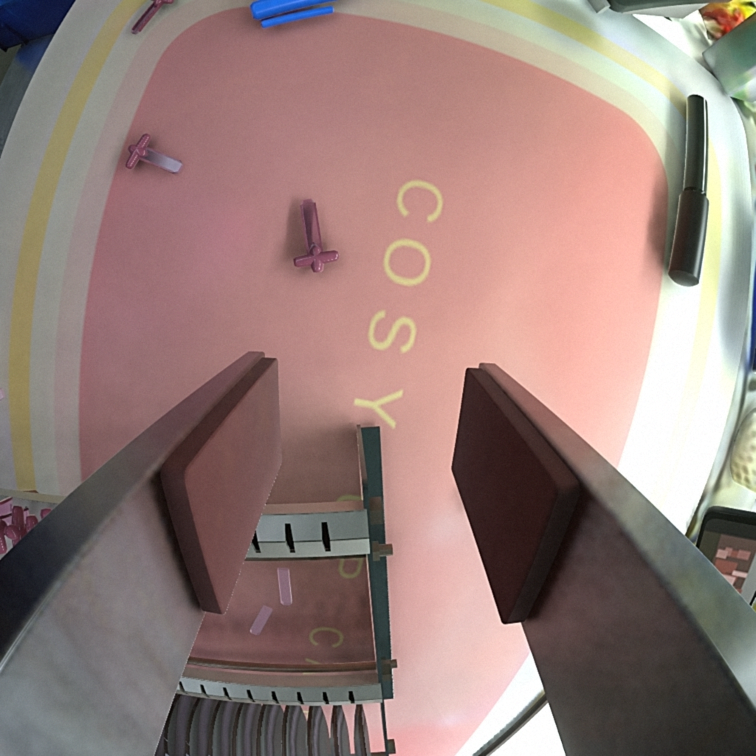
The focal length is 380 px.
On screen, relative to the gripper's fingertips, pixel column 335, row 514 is lower.
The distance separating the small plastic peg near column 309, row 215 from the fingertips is 101 mm.
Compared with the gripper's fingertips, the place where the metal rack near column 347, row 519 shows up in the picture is lower.
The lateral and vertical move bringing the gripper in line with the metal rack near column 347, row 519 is 7 mm to the left and 38 mm down.
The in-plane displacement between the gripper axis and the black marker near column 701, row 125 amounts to 198 mm to the right and 133 mm up.
